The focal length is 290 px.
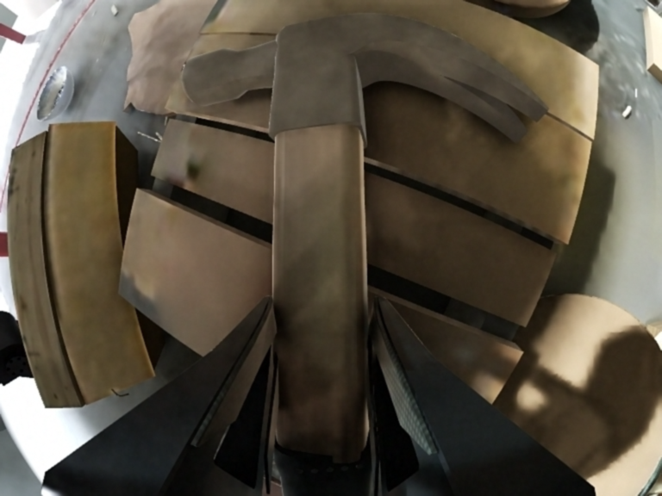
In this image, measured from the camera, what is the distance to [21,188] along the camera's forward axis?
0.415 ft

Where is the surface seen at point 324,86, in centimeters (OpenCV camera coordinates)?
(-0.2, -5.3, 8.4)

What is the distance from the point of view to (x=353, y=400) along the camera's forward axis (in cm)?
7.8

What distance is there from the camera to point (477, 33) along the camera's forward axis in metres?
0.094

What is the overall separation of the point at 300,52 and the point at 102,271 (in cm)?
19.8

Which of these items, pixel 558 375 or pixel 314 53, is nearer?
pixel 314 53

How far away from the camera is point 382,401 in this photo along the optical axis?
7.5cm

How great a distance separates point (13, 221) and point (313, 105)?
0.805 feet

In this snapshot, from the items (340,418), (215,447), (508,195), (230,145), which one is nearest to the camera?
(215,447)

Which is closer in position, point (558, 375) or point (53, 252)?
point (558, 375)

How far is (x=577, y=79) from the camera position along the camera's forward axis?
8.4cm

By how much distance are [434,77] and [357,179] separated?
54 millimetres

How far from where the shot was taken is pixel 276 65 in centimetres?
9.0

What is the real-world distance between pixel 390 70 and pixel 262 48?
0.051 meters

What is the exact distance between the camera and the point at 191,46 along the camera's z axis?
211 millimetres

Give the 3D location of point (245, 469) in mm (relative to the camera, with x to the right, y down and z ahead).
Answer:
(-24, 63, 62)

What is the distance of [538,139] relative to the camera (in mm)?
94
